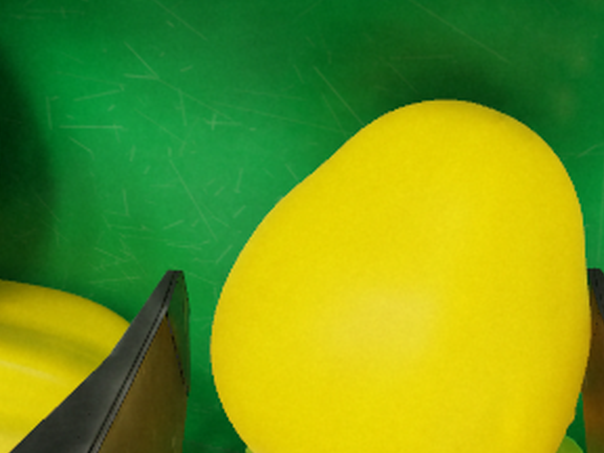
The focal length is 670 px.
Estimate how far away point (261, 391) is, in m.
0.115
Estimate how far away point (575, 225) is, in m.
0.127
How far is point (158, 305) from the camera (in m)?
0.135
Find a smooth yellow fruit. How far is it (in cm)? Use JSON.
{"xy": [445, 238], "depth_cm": 11.2}
